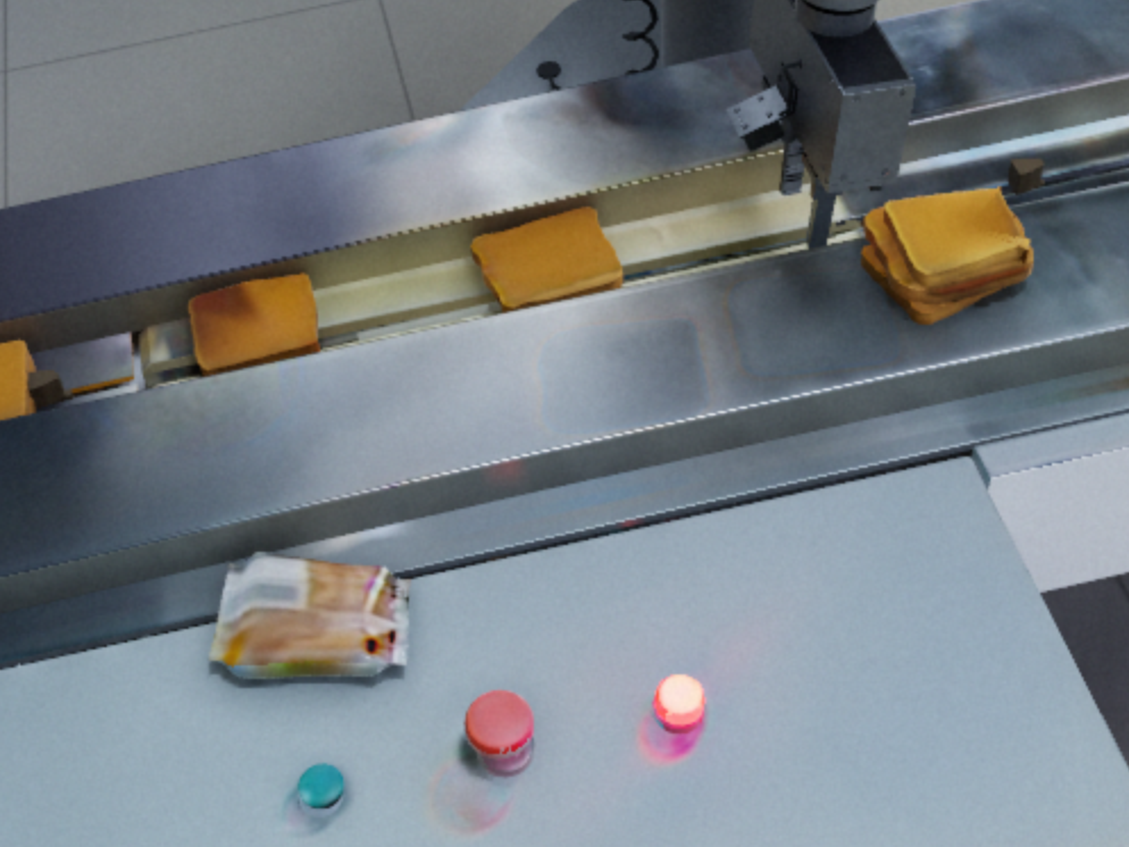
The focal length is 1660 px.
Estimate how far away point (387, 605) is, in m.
0.975
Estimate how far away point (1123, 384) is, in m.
1.048
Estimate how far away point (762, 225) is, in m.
1.178
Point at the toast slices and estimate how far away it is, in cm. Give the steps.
Position in the image: (943, 244)
Edges: (897, 247), (1013, 218)
Apparent size = √((1013 − 897)² + (247 − 218)²) = 120 px
Real size ≈ 7.7 cm
Depth = focal length × real size / apparent size = 1660 × 7.7 / 120 = 106.5 cm
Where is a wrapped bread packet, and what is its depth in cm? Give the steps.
Position in the image: (280, 623)
Edges: (218, 613), (408, 620)
Apparent size = √((408 − 218)² + (620 − 613)²) = 190 px
Real size ≈ 11.3 cm
Depth = focal length × real size / apparent size = 1660 × 11.3 / 190 = 98.7 cm
